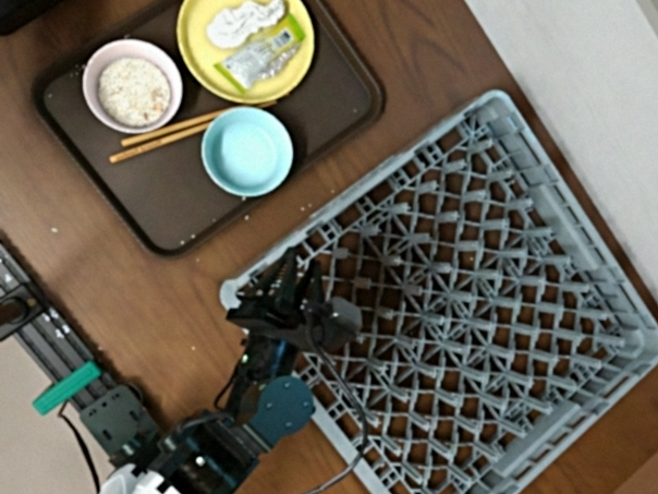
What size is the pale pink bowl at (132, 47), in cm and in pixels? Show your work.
Real size: about 11.9 cm
Edge pixels: (84, 86), (181, 86)
Apparent size = 181 - 84 = 97 px
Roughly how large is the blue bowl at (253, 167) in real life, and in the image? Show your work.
Real size: about 11.8 cm
Edge pixels: (202, 151), (291, 151)
Apparent size = 291 - 202 = 89 px
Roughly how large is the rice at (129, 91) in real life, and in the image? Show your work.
Real size: about 8.8 cm
Edge pixels: (99, 91), (169, 91)
Apparent size = 169 - 99 = 70 px
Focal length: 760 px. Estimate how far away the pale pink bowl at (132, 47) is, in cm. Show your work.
Depth = focal length * real size / apparent size = 760 * 11.9 / 97 = 93.2 cm
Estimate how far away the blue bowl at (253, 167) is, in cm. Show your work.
Depth = focal length * real size / apparent size = 760 * 11.8 / 89 = 100.8 cm
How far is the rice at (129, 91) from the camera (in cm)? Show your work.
Depth = focal length * real size / apparent size = 760 * 8.8 / 70 = 95.5 cm
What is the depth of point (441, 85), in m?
1.165
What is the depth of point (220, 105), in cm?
106.0
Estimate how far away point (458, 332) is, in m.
1.169
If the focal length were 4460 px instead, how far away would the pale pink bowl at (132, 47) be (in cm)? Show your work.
Depth = focal length * real size / apparent size = 4460 * 11.9 / 97 = 547.2 cm
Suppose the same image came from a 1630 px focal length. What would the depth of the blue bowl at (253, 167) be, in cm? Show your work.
Depth = focal length * real size / apparent size = 1630 * 11.8 / 89 = 216.1 cm
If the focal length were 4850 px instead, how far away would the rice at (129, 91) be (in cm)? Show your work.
Depth = focal length * real size / apparent size = 4850 * 8.8 / 70 = 609.7 cm
